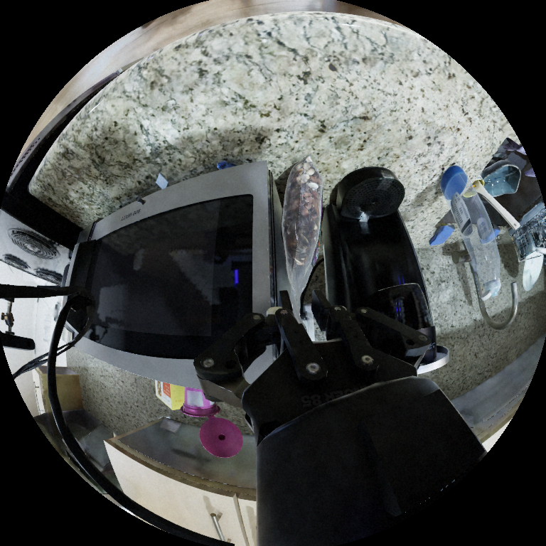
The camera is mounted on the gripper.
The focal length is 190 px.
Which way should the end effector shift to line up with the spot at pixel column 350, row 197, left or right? Easy: right.
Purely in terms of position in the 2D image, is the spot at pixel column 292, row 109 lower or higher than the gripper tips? The spot at pixel column 292, row 109 is higher in the 2D image.
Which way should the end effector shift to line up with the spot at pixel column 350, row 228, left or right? Easy: right.
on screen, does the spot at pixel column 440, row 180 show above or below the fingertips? The spot at pixel column 440, row 180 appears above the fingertips in the shot.
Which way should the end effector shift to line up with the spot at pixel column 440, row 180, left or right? Easy: right.
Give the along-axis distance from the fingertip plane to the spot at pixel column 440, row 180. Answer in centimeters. The spot at pixel column 440, row 180: 11.5 cm.
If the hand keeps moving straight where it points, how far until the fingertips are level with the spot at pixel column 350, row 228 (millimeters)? 190 mm in the pointing direction.
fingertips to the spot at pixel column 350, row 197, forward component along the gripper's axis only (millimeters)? The spot at pixel column 350, row 197: 146 mm.
